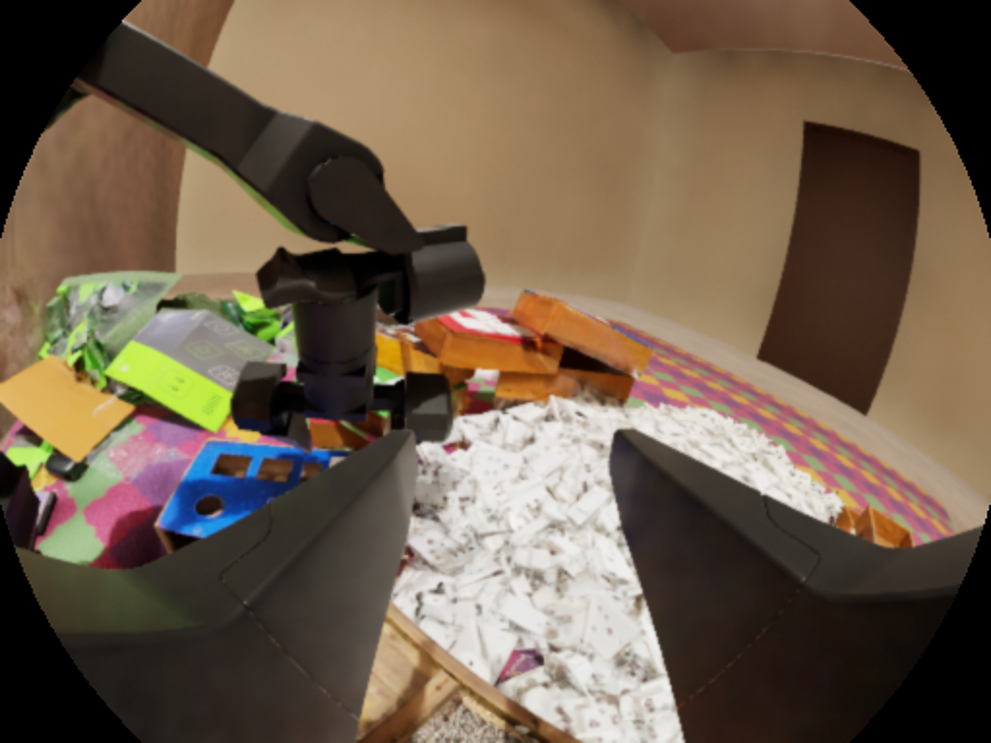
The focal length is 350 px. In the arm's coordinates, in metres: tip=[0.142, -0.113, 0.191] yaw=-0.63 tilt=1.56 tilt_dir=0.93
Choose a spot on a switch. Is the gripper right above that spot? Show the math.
Switch: at (548, 461)
Where the gripper would land: (438, 699)
Error right in the picture ≈ 0.096 m
Error up in the picture ≈ 0.268 m
Picture right, in the arm's axes = (cos(yaw), sin(yaw)) = (cos(-0.63), sin(-0.63)) = (0.808, -0.589)
Picture up, in the arm's axes = (-sin(yaw), cos(yaw)) = (0.589, 0.808)
Move = error right × picture right + error up × picture up = 0.096 × (0.808, -0.589) + 0.268 × (0.589, 0.808) = (0.235, 0.160) m
Goal = tip + move = (0.142, -0.113) + (0.235, 0.160) = (0.377, 0.047) m
Length of the move = √(0.235² + 0.160²) = 0.284 m
Lined up (within 0.02 m)? 0.284 ≥ 0.02, so no
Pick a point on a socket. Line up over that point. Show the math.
Socket: at (510, 467)
Where the gripper would land: (438, 699)
Error right in the picture ≈ 0.054 m
Error up in the picture ≈ 0.266 m
Picture right, in the arm's axes = (cos(yaw), sin(yaw)) = (cos(-0.63), sin(-0.63)) = (0.808, -0.589)
Picture up, in the arm's axes = (-sin(yaw), cos(yaw)) = (0.589, 0.808)
Move = error right × picture right + error up × picture up = 0.054 × (0.808, -0.589) + 0.266 × (0.589, 0.808) = (0.200, 0.183) m
Goal = tip + move = (0.142, -0.113) + (0.200, 0.183) = (0.342, 0.070) m
Length of the move = √(0.200² + 0.183²) = 0.271 m
Lined up before moving (within 0.02 m)? 0.271 ≥ 0.02, so no
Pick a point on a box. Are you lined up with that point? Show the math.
Box: at (568, 324)
Where the gripper would land: (438, 699)
Error right in the picture ≈ 0.109 m
Error up in the picture ≈ 0.402 m
Picture right, in the arm's axes = (cos(yaw), sin(yaw)) = (cos(-0.63), sin(-0.63)) = (0.808, -0.589)
Picture up, in the arm's axes = (-sin(yaw), cos(yaw)) = (0.589, 0.808)
Move = error right × picture right + error up × picture up = 0.109 × (0.808, -0.589) + 0.402 × (0.589, 0.808) = (0.325, 0.261) m
Goal = tip + move = (0.142, -0.113) + (0.325, 0.261) = (0.467, 0.148) m
Length of the move = √(0.325² + 0.261²) = 0.417 m
Lined up (within 0.02 m)? 0.417 ≥ 0.02, so no
